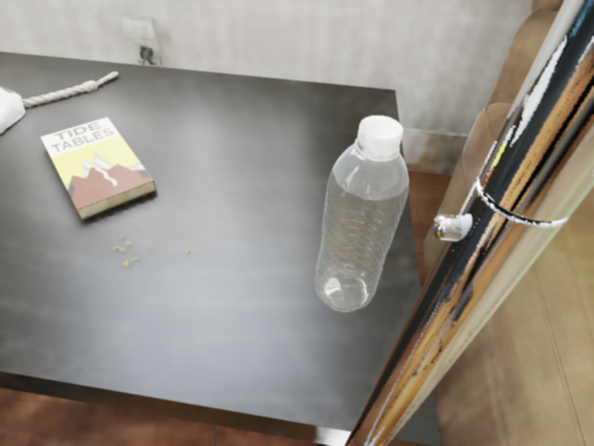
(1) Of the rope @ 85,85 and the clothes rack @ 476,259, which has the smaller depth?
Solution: the clothes rack
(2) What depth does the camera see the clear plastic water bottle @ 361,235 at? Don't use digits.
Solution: three hundred two millimetres
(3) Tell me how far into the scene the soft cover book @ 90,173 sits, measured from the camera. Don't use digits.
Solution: four hundred eighty-eight millimetres
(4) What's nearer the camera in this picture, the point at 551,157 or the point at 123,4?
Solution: the point at 551,157
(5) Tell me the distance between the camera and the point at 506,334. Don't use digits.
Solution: four hundred forty-eight millimetres
